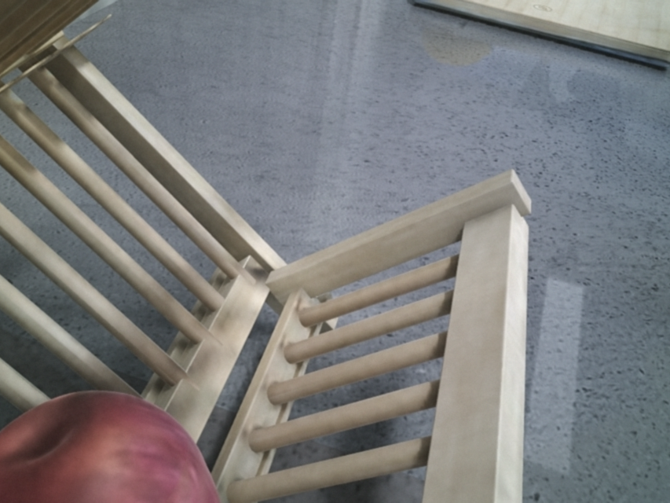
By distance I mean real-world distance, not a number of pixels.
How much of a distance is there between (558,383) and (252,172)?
23.6 centimetres

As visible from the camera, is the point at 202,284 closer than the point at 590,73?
Yes

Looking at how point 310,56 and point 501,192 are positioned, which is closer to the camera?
point 501,192

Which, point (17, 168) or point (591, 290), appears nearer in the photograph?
point (17, 168)

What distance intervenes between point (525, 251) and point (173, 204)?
0.144m

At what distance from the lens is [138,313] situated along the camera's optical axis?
356mm

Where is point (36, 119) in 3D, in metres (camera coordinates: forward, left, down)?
(0.260, 0.110, -0.049)

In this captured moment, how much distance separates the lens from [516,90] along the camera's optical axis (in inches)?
24.69

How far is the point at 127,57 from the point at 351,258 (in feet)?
1.227

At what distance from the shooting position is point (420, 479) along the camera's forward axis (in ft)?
0.982

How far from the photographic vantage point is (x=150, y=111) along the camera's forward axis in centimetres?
51.8

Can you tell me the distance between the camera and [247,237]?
32.4cm

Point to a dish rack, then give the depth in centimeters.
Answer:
[486, 266], 24.2 centimeters

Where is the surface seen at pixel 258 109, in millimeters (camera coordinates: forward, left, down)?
(540, 59, -109)

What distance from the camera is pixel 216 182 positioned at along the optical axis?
456mm

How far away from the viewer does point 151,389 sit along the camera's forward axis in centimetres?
26.3

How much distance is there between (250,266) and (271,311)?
58mm

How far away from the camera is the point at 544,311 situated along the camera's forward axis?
1.296 feet
